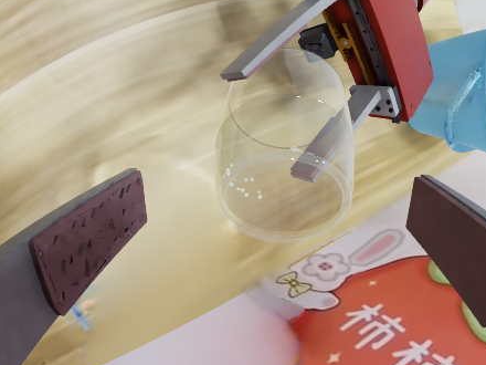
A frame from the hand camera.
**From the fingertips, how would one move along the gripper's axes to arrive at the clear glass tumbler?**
right: 0.2 inches, up: 1.1 inches, forward: 1.0 inches

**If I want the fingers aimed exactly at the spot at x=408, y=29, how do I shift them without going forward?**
right: 4.0 inches, up: 3.8 inches

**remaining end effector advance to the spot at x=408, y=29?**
5.6 inches

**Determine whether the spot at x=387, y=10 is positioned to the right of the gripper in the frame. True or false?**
true

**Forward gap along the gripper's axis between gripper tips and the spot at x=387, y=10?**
4.7 inches

